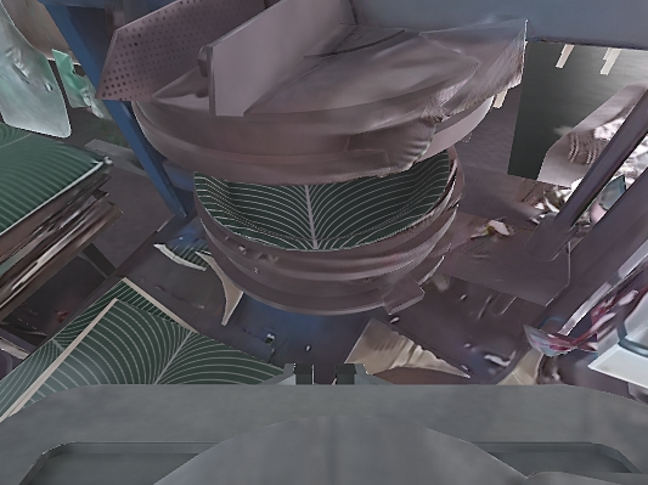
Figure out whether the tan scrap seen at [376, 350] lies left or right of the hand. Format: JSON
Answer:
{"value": "right"}
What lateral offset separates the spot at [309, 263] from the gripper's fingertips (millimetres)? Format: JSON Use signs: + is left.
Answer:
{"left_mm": 11}
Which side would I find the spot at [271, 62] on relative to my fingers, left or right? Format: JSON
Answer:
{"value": "left"}
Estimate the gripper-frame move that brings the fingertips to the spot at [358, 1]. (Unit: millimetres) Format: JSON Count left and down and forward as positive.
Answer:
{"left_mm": -26, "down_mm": -247, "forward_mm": 59}
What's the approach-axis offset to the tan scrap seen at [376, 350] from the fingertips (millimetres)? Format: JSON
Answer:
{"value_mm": 277}
